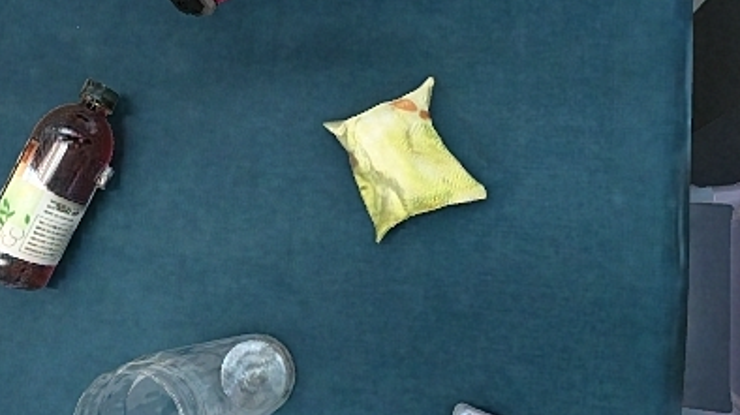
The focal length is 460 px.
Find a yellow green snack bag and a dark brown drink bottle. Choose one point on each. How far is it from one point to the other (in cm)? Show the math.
Yellow green snack bag: at (393, 179), depth ≈ 35.9 cm
Dark brown drink bottle: at (70, 145), depth ≈ 38.5 cm
Difference in the image plane ≈ 26.8 cm
Depth difference = 38.5 - 35.9 = 2.6 cm
Distance = √(difference in the image plane² + depth difference²) = √(26.8² + 2.6²) = 26.9 cm
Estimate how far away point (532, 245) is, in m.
0.360
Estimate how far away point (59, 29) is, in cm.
46.9
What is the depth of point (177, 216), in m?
0.422
